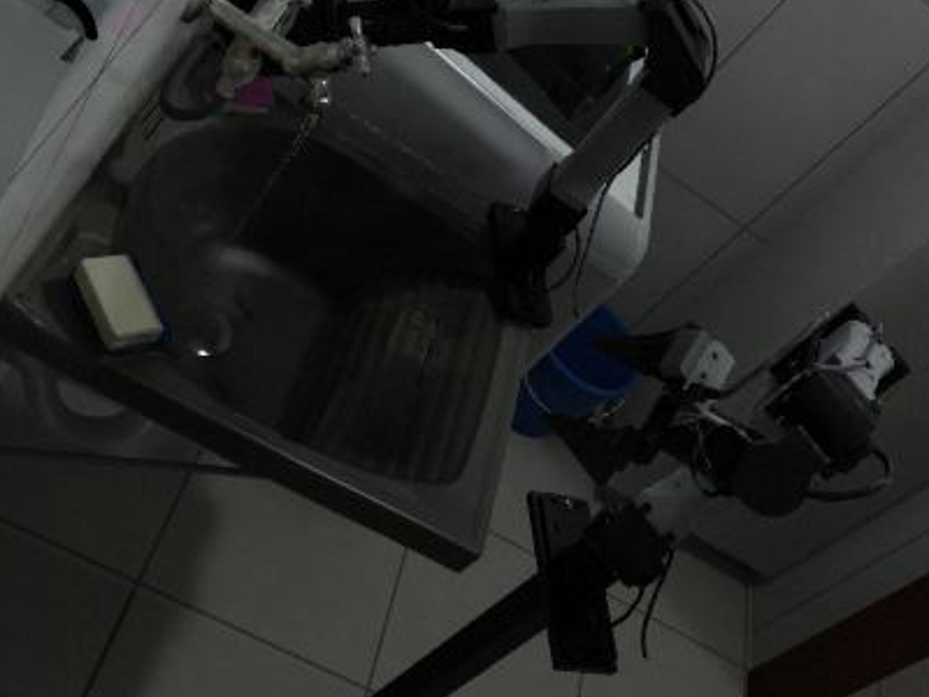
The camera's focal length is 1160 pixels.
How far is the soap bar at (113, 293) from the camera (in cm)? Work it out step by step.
Actual span ≈ 9.6 cm
Opposite edges: (95, 258), (139, 345)
Apparent span = sqrt((139 - 95)^2 + (345 - 258)^2) = 97 px
Depth = focal length * actual span / apparent span = 1160 * 9.6 / 97 = 114.8 cm
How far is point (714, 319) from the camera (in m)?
2.635
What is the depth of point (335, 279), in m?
1.575
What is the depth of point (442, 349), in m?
1.457
